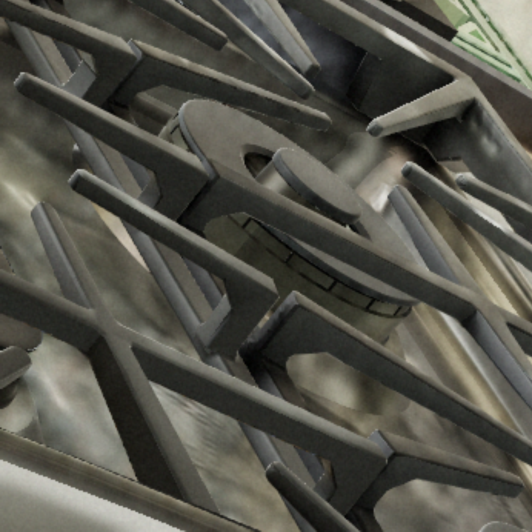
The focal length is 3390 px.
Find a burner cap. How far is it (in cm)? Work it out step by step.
Location: (306, 171)
Opposite edges: (275, 152), (358, 218)
Size in the image = √((358 - 275)² + (218 - 152)²) = 106 px
Actual size ≈ 3.9 cm
Distance = focal length × actual size / size in the image = 3390 × 3.9 / 106 = 124.7 cm
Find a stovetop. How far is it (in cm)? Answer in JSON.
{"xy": [469, 140], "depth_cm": 142.4}
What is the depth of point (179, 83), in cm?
116.3
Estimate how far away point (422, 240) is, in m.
1.20
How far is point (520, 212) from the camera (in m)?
1.32
